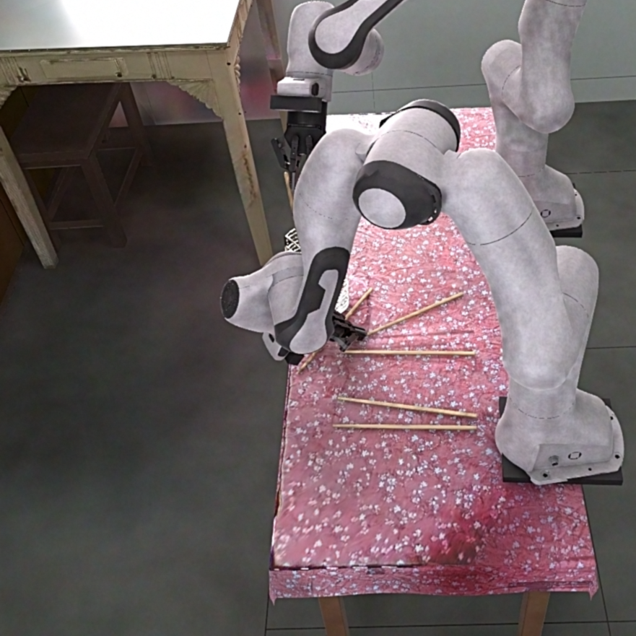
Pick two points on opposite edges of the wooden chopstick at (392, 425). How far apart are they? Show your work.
True size ≈ 26.6 cm
Edge pixels: (332, 425), (477, 427)
Size in the image = √((477 - 332)² + (427 - 425)²) = 145 px
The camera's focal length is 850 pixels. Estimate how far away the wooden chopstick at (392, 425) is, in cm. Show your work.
Depth = focal length × true size / size in the image = 850 × 26.6 / 145 = 155.9 cm
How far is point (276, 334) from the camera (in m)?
1.411
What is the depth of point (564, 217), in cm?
189.5
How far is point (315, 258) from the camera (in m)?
1.286
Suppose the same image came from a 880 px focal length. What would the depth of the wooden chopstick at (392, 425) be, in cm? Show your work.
Depth = focal length × true size / size in the image = 880 × 26.6 / 145 = 161.4 cm
